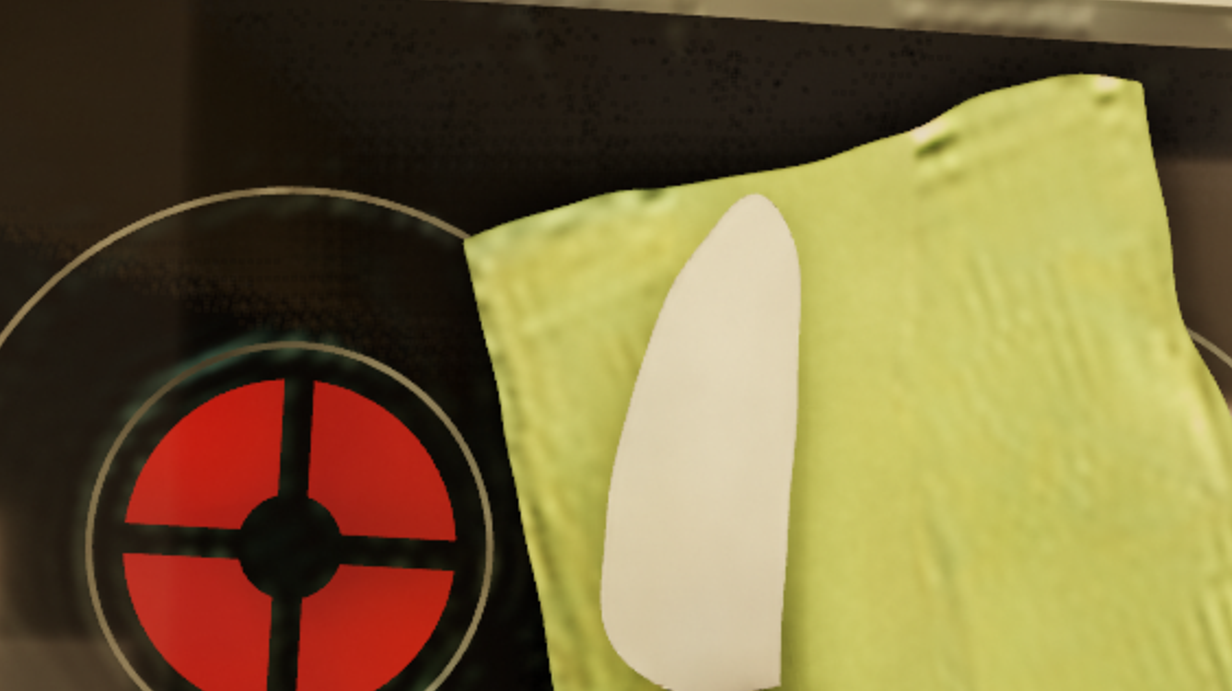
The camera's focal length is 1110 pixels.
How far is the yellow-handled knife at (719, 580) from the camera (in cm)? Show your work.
Physical size ≈ 2.6 cm
Opposite edges: (602, 585), (785, 578)
Size in the image = √((785 - 602)² + (585 - 578)²) = 183 px
Depth = focal length · physical size / size in the image = 1110 · 2.6 / 183 = 15.8 cm
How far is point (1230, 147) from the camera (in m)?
0.169
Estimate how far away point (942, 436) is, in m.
0.160
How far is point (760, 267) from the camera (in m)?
0.157
